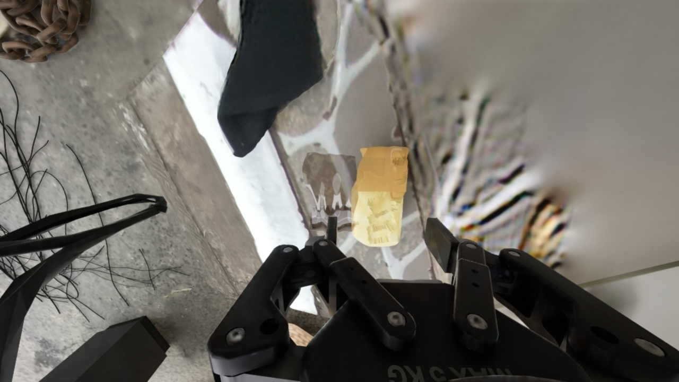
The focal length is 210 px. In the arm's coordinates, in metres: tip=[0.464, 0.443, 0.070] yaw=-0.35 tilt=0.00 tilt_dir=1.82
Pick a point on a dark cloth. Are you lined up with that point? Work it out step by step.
Dark cloth: at (279, 49)
Going straight down, the gripper lands at: (377, 218)
Gap right in the picture ≈ -0.081 m
Gap up in the picture ≈ 0.131 m
Picture right, in the arm's axes = (cos(yaw), sin(yaw)) = (cos(-0.35), sin(-0.35)) = (0.939, -0.343)
Picture up, in the arm's axes = (-sin(yaw), cos(yaw)) = (0.343, 0.939)
Move = gap right × picture right + gap up × picture up = -0.081 × (0.939, -0.343) + 0.131 × (0.343, 0.939) = (-0.031, 0.151) m
New position = tip + move = (0.464, 0.443) + (-0.031, 0.151) = (0.433, 0.594) m
Distance to move = √((-0.031)² + 0.151²) = 0.154 m
Lined up (within 0.02 m)? 0.154 ≥ 0.02, so no
